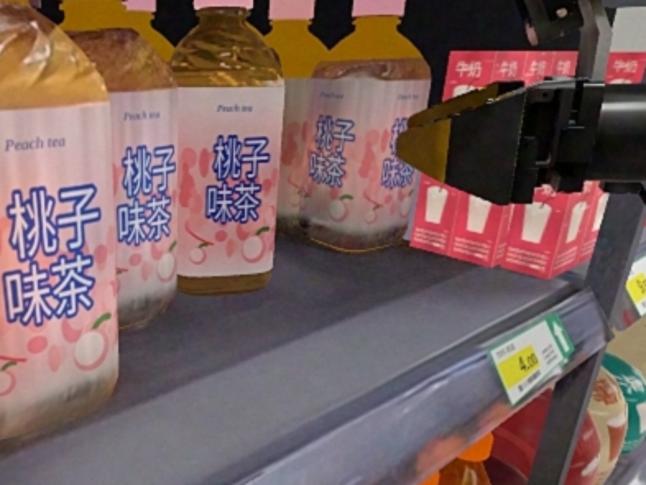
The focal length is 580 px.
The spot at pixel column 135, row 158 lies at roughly thirty-two centimetres from the camera.
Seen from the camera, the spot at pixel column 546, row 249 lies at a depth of fifty-three centimetres.
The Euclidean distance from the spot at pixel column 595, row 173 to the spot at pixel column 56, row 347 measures thirty-three centimetres.
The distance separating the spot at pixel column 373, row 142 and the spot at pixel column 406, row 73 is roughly six centimetres.
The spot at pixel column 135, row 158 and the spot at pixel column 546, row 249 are thirty-four centimetres apart.
